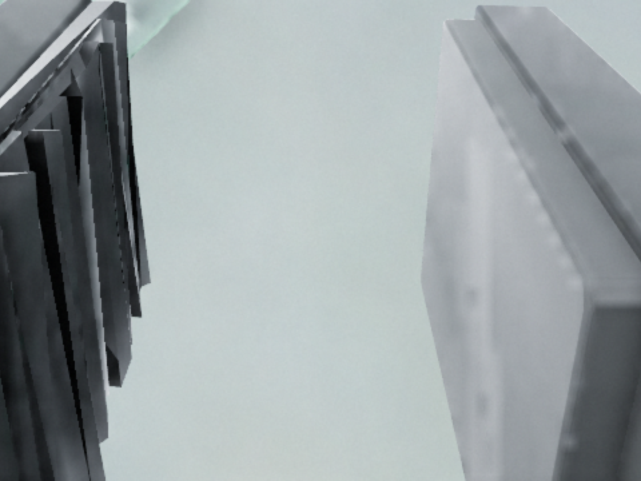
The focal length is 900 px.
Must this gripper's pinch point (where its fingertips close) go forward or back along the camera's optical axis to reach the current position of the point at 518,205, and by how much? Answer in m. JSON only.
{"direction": "back", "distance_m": 0.034}

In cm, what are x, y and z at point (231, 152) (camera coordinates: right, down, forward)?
(-2.0, -2.0, 20.6)

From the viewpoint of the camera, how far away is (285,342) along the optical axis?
0.20 m

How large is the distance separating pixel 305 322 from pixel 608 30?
0.10 metres

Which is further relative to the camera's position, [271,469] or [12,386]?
[271,469]

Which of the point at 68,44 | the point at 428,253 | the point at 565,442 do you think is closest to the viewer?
the point at 565,442

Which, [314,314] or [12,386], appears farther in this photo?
[314,314]

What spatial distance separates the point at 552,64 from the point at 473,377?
2.3 cm

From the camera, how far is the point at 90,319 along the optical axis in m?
0.07

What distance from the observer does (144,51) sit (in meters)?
0.21

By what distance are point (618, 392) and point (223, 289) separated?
16.7cm

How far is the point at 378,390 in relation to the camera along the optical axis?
204 mm

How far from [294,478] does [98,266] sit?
0.14 meters

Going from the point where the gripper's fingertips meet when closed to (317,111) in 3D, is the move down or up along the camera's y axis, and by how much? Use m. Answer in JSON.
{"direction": "up", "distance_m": 0.022}

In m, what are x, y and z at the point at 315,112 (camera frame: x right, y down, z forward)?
(-0.001, -0.029, 0.208)

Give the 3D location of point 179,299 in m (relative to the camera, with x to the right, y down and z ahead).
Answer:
(-0.032, 0.013, 0.203)

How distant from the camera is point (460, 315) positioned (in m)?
0.07

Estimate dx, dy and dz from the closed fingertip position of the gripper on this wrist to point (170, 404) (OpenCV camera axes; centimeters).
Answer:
(-3.0, 4.4, 11.7)

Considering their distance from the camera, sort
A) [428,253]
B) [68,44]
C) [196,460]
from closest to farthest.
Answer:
[68,44]
[428,253]
[196,460]

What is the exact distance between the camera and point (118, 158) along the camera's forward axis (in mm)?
72

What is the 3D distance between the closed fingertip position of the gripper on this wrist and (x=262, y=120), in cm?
12.5

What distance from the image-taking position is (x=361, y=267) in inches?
8.09

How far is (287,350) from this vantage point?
0.667 feet

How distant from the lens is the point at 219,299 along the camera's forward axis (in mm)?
203

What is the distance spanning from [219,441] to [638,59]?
132mm

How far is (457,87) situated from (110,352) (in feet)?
0.12

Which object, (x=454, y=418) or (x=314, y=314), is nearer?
(x=454, y=418)
